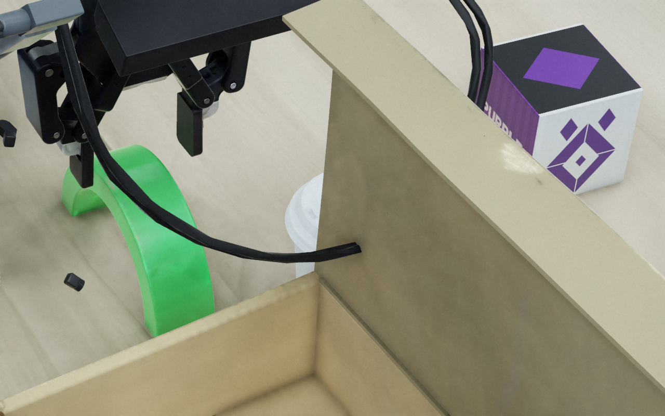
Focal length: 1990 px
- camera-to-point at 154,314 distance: 1216 mm
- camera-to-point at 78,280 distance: 1046 mm
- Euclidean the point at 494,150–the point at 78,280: 246 mm
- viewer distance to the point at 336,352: 1173 mm
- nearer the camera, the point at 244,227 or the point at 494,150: the point at 494,150
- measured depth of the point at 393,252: 1080 mm
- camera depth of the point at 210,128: 1384 mm
